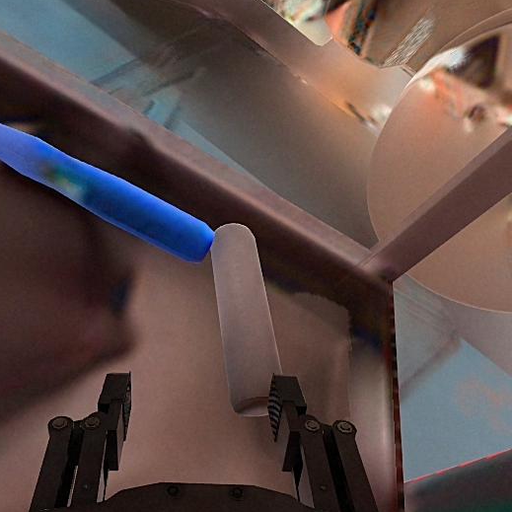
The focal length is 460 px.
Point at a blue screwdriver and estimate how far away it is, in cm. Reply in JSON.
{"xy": [36, 154], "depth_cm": 29.7}
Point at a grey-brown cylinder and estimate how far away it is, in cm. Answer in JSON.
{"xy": [245, 302], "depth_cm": 29.3}
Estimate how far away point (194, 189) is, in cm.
37.0
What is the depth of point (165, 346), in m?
0.29
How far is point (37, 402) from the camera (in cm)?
23.5
